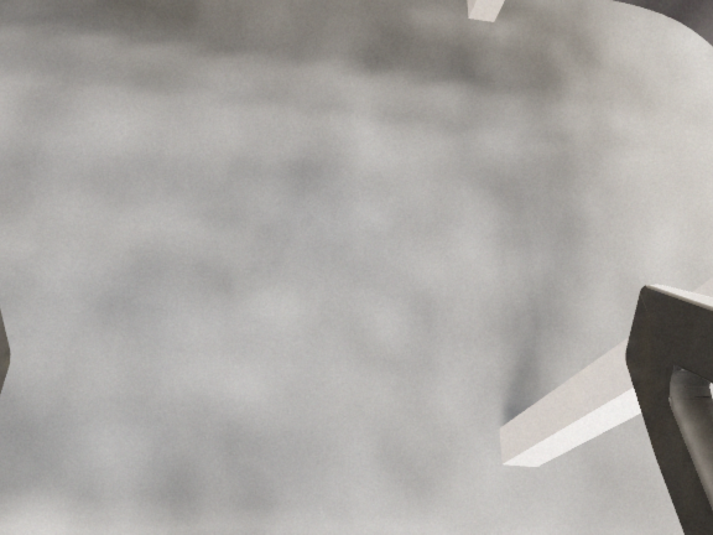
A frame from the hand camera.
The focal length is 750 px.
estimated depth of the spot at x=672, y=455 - 11cm.
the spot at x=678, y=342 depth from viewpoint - 11cm.
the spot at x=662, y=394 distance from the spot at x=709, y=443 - 1cm.
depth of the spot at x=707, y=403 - 11cm.
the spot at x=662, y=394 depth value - 11cm.
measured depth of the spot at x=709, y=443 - 10cm.
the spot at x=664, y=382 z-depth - 11cm.
